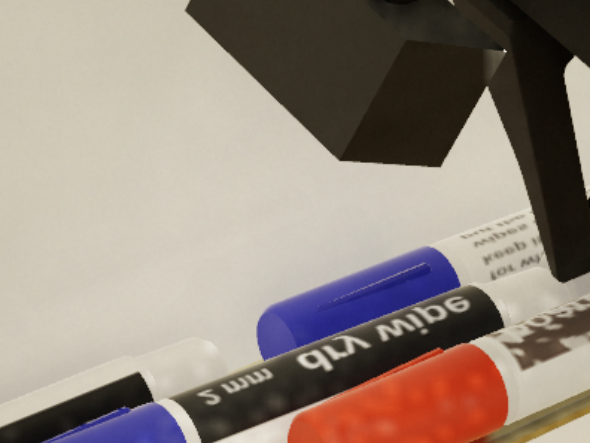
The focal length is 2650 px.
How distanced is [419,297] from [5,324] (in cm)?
9.0

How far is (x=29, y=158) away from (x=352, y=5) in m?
0.11

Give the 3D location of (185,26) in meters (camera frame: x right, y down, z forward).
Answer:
(-0.021, -0.037, 0.505)

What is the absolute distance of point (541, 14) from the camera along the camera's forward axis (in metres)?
0.47

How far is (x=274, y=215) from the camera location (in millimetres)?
537

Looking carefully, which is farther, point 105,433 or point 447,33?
point 105,433

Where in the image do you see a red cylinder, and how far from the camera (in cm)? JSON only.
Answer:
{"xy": [405, 401], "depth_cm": 50.1}

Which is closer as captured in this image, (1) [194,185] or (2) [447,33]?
(2) [447,33]

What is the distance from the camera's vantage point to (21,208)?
49.5cm

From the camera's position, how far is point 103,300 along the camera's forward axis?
51.6 centimetres

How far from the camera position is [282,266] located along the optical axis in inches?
21.41

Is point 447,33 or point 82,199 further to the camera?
point 82,199

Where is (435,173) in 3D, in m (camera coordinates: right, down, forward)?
(0.030, -0.010, 0.562)

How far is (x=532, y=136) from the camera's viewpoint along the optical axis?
0.49 m

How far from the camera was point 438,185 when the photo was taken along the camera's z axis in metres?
0.56

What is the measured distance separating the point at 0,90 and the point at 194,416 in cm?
7.2

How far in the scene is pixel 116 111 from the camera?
0.50m

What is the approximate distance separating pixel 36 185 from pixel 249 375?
5.5cm
